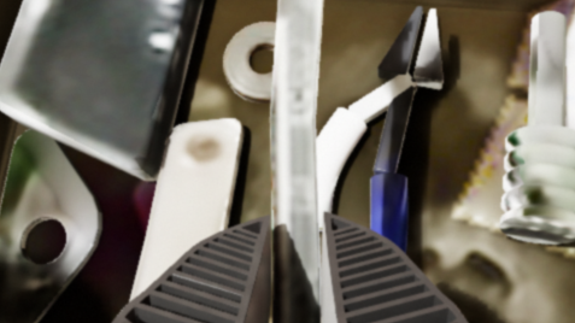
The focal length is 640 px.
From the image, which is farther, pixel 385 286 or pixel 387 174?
pixel 387 174

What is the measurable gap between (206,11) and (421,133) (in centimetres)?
11.5

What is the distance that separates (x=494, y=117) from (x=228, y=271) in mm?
171

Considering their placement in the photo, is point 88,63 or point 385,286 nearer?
point 385,286

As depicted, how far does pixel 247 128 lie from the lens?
10.89 inches

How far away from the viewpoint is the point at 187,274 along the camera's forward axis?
0.413 feet

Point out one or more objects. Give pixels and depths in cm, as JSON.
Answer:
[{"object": "metal hanger plate", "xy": [29, 292], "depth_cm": 26.5}, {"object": "dark grey metal block", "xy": [64, 47], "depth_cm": 27.4}, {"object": "large metal washer", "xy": [250, 89], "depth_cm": 27.8}, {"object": "ribbed metal cylinder", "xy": [555, 188], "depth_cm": 21.7}]

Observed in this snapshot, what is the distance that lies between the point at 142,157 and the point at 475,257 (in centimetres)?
13.7

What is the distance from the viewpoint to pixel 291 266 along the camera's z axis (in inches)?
5.98

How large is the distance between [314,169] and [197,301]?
4.8 cm

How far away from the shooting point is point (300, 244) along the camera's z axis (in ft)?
0.50

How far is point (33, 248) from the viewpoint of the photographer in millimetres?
275

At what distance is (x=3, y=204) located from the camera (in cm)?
27.8

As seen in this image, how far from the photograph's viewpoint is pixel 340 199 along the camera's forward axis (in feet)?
0.86

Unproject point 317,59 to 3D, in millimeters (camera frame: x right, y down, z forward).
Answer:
(8, -26, 160)

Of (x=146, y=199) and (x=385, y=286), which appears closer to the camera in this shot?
(x=385, y=286)

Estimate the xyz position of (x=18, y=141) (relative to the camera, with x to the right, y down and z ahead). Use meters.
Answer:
(-0.118, -0.009, 0.286)

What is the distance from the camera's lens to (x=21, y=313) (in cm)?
26.2
